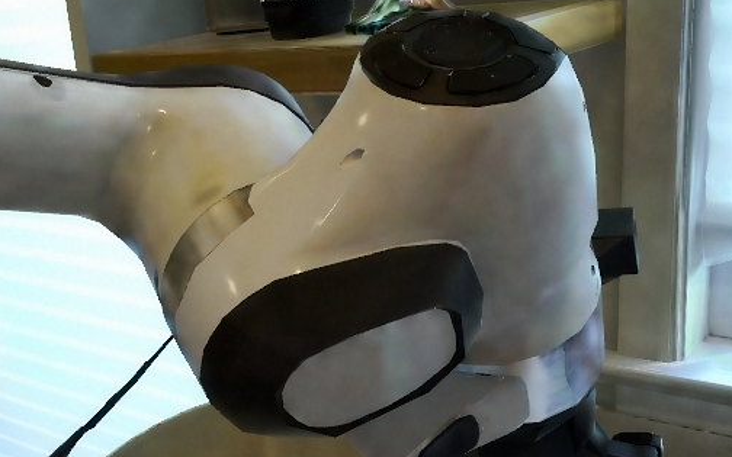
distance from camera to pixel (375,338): 369 mm
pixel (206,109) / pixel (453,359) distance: 145 mm
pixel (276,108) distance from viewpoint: 451 mm
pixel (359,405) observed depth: 387 mm
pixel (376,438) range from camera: 449 mm
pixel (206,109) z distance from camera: 434 mm
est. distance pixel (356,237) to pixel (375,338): 36 mm
